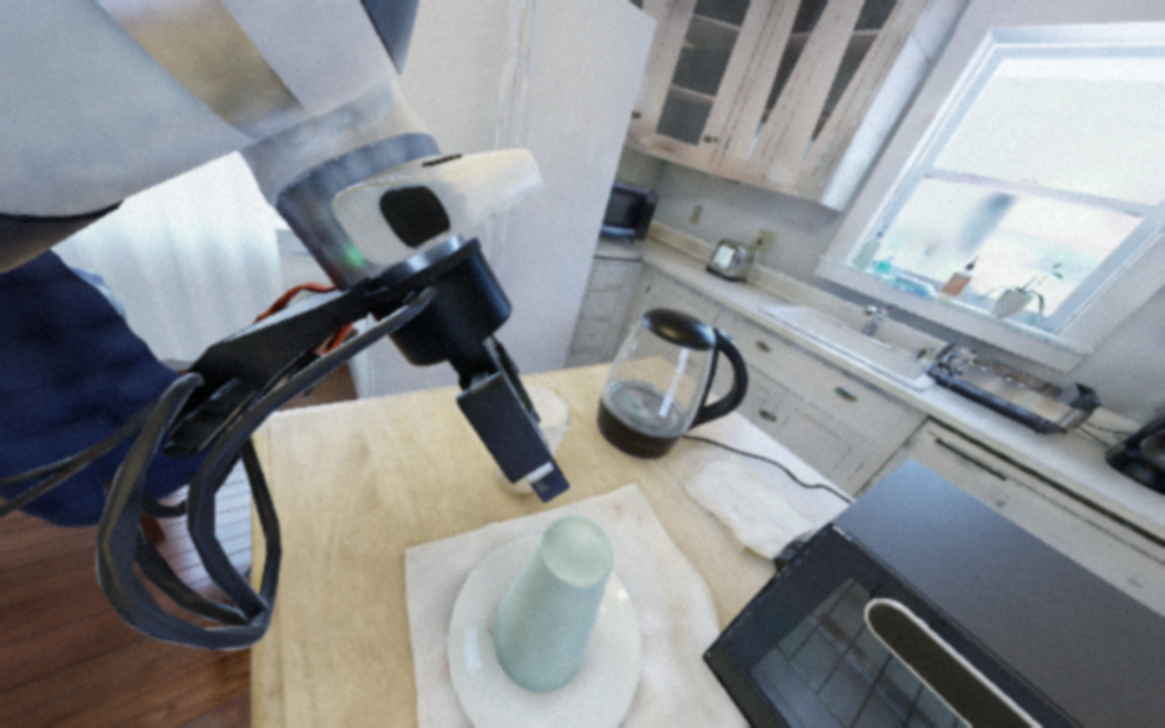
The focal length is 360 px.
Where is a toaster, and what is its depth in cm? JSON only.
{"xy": [738, 255], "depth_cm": 194.5}
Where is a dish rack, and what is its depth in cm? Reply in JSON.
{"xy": [1023, 392], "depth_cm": 117.8}
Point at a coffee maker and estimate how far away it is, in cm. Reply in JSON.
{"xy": [1151, 475], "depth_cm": 103.4}
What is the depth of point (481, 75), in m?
1.081
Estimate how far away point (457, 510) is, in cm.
41.8
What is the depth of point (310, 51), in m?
0.095
